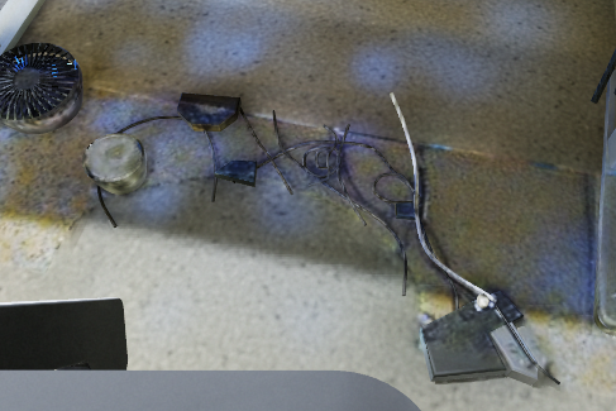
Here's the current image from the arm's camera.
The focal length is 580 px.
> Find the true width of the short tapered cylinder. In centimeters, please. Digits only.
12
